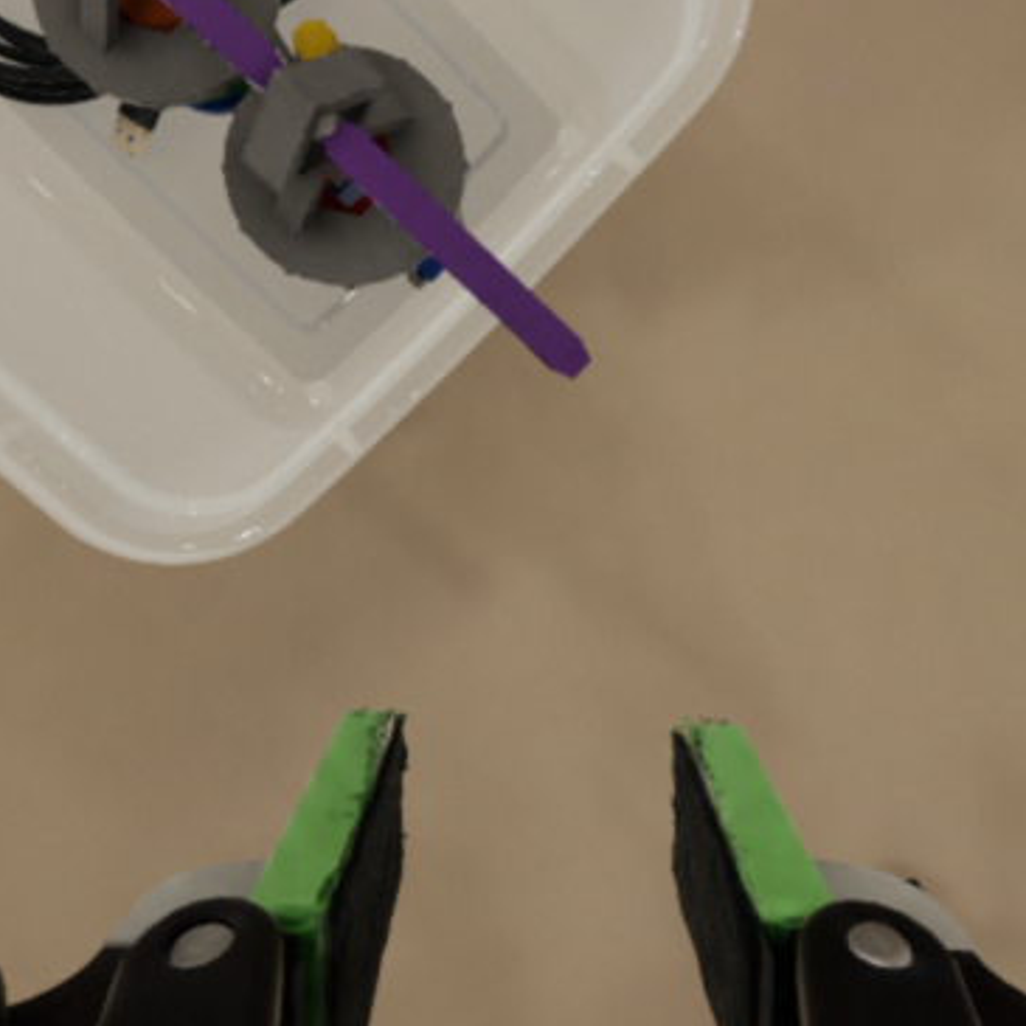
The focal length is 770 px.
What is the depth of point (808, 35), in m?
0.289
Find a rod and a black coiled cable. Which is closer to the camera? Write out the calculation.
Rod: pixel (521, 324), depth ≈ 16.4 cm
Black coiled cable: pixel (46, 74), depth ≈ 26.9 cm
Depths: 16.4 < 26.9
Answer: rod
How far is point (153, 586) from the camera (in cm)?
29.7
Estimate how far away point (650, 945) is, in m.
0.304
